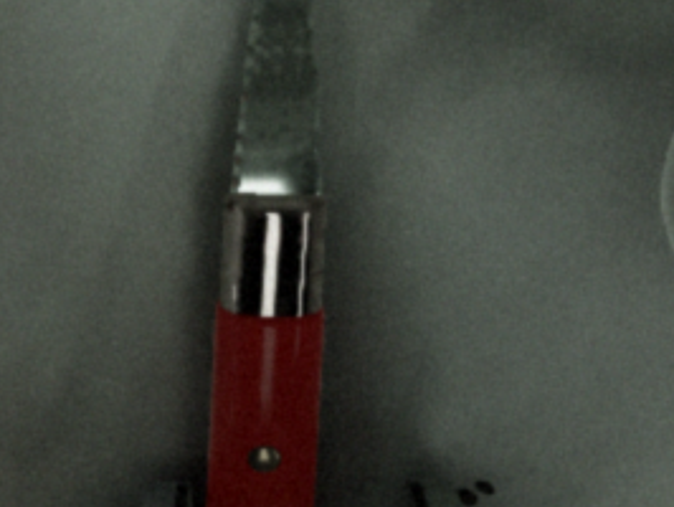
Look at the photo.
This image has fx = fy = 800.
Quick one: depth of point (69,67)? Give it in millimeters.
Approximately 91 mm

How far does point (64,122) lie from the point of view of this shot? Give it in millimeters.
Approximately 94 mm

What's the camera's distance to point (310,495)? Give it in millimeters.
Approximately 112 mm

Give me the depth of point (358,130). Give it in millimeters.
Approximately 100 mm

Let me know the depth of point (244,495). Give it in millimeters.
Approximately 108 mm

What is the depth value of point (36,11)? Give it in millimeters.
Approximately 88 mm

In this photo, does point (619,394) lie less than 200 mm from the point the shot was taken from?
Yes

